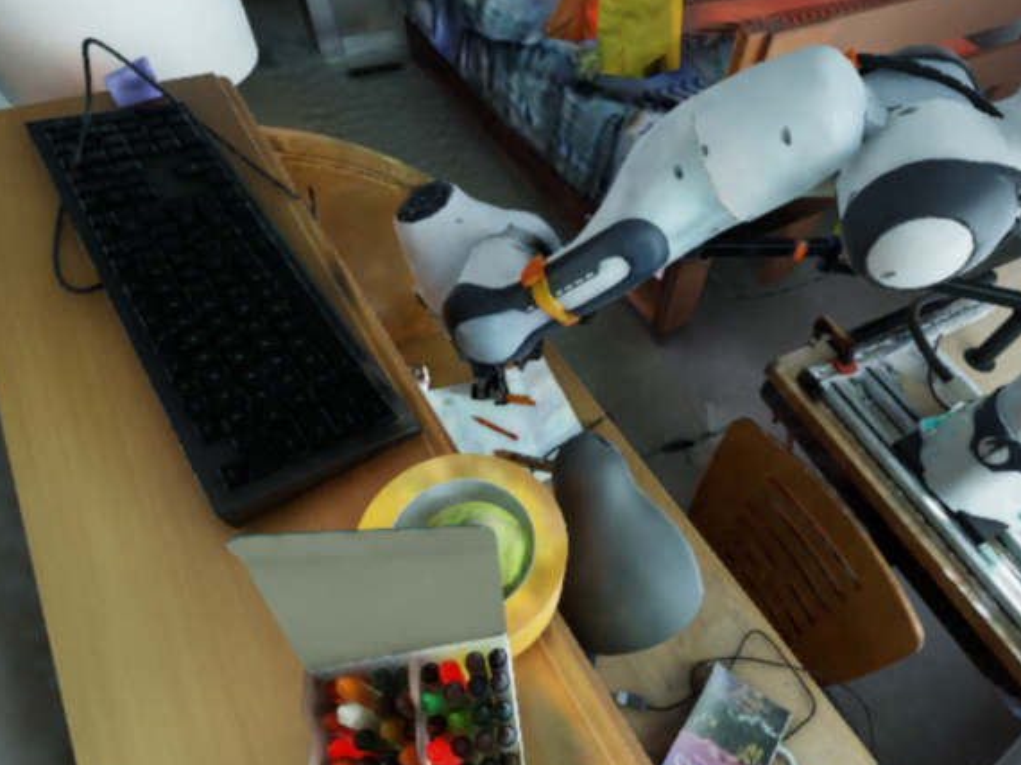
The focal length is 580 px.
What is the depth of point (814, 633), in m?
0.899
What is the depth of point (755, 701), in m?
0.698
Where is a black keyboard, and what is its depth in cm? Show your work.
Location: (156, 219)
Opposite edges: (125, 329), (289, 243)
Apparent size = sqrt((289 - 125)^2 + (329 - 243)^2) = 185 px
Real size: about 13.1 cm
Distance from the camera = focal length * real size / apparent size = 580 * 13.1 / 185 = 41.1 cm
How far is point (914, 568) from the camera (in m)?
0.843
